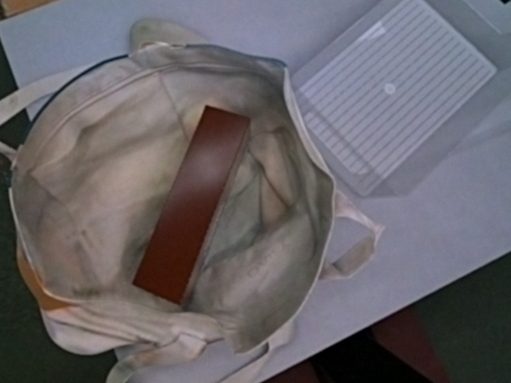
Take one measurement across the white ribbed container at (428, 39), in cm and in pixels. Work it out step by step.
True size ≈ 16.0 cm
Edge pixels: (363, 16), (475, 130)
Size in the image = √((475 − 363)² + (130 − 16)²) = 160 px
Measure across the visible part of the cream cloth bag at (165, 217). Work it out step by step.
True size ≈ 27.8 cm
Edge pixels: (35, 297), (307, 132)
Size in the image = √((307 − 35)² + (297 − 132)²) = 318 px
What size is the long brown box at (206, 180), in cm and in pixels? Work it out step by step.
True size ≈ 18.0 cm
Edge pixels: (158, 297), (234, 113)
Size in the image = √((234 − 158)² + (297 − 113)²) = 199 px
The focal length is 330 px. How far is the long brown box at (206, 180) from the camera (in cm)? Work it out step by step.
Depth = focal length × true size / size in the image = 330 × 18.0 / 199 = 29.8 cm
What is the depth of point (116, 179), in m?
0.362
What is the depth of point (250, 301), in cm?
30.9
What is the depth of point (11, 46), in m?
0.404
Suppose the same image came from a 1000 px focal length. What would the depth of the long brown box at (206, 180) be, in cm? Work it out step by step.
Depth = focal length × true size / size in the image = 1000 × 18.0 / 199 = 90.5 cm
